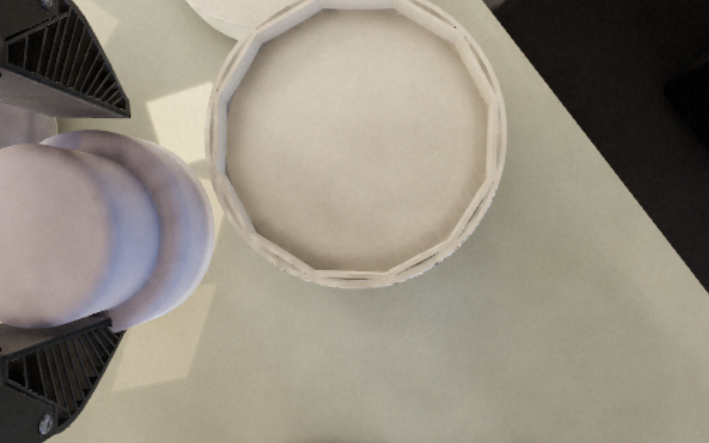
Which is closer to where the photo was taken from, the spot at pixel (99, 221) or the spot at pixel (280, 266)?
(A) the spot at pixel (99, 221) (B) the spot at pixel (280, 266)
A
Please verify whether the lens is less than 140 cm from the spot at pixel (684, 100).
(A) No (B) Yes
B
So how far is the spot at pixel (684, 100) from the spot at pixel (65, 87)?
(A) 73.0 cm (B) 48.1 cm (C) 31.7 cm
A
